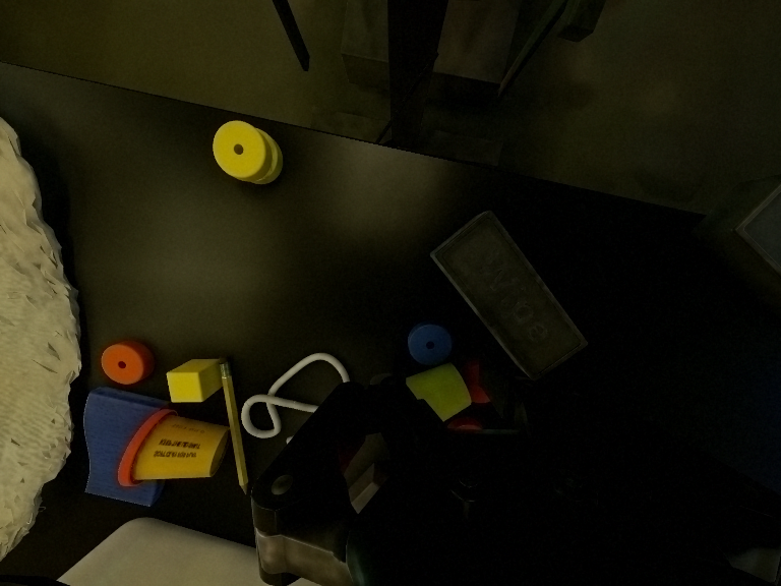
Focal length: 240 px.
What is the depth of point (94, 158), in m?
0.187
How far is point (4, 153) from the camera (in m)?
0.163
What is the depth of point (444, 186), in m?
0.187
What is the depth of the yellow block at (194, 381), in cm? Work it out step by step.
Actual size ≈ 3.6 cm
Edge pixels: (194, 359), (194, 401)
Apparent size = 401 - 359 = 42 px
Distance from the camera = focal length * actual size / apparent size = 240 * 3.6 / 42 = 20.6 cm
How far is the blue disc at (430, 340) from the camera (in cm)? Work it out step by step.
Actual size ≈ 3.7 cm
Edge pixels: (430, 320), (430, 365)
Apparent size = 365 - 320 = 45 px
Distance from the camera = focal length * actual size / apparent size = 240 * 3.7 / 45 = 19.7 cm
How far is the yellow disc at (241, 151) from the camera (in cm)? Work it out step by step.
Actual size ≈ 3.6 cm
Edge pixels: (223, 170), (260, 133)
Apparent size = sqrt((260 - 223)^2 + (170 - 133)^2) = 52 px
Distance from the camera = focal length * actual size / apparent size = 240 * 3.6 / 52 = 16.6 cm
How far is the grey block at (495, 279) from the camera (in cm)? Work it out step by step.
Actual size ≈ 12.8 cm
Edge pixels: (458, 229), (558, 365)
Apparent size = sqrt((558 - 458)^2 + (365 - 229)^2) = 169 px
Distance from the camera = focal length * actual size / apparent size = 240 * 12.8 / 169 = 18.2 cm
